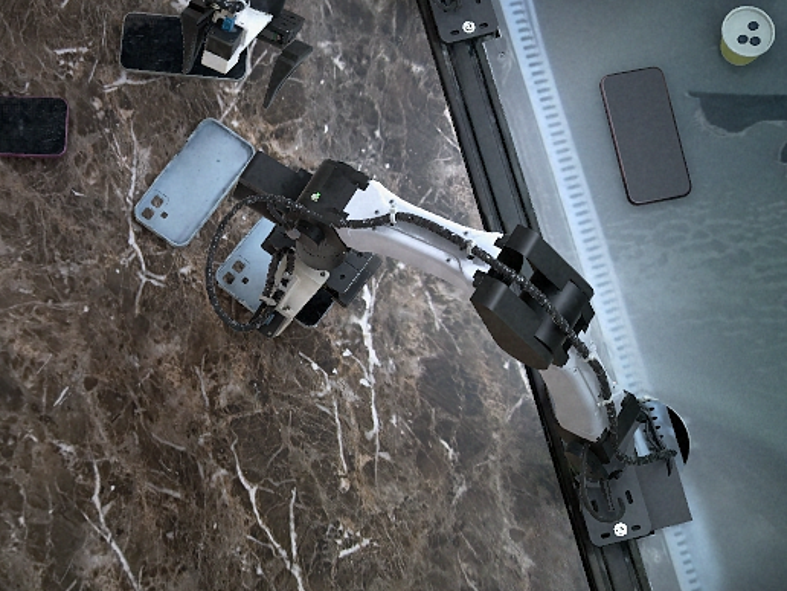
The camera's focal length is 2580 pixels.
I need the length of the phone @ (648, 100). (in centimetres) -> 16 cm
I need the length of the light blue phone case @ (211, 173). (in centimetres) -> 15 cm
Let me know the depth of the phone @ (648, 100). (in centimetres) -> 298 cm
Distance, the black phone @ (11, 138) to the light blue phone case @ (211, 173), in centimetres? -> 23 cm
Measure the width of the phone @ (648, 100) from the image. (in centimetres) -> 8 cm
